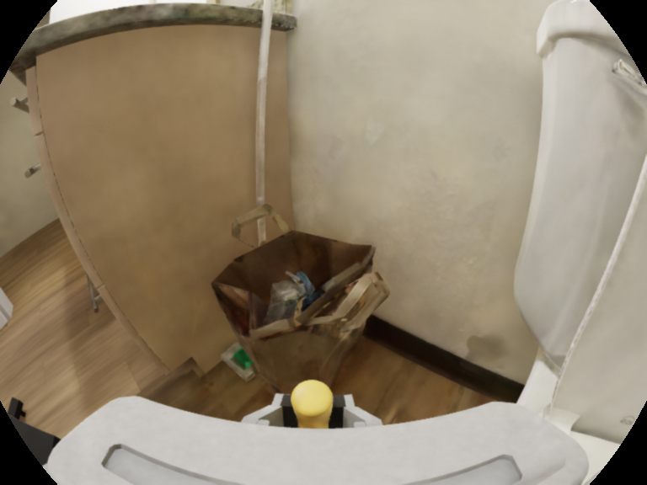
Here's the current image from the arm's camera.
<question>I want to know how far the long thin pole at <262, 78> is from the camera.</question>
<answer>Approximately 0.388 m.</answer>
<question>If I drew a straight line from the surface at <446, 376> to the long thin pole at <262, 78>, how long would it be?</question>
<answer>Straight line: 0.878 m.</answer>
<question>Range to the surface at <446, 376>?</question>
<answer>0.595 m, roughly.</answer>
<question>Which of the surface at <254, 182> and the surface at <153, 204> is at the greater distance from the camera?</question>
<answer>The surface at <254, 182> is further.</answer>
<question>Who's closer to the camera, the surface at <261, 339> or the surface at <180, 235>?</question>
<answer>The surface at <261, 339> is closer.</answer>
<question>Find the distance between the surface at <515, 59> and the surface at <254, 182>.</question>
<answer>It's about 0.573 m.</answer>
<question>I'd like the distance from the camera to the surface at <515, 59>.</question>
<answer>It's roughly 0.217 m from the lens.</answer>
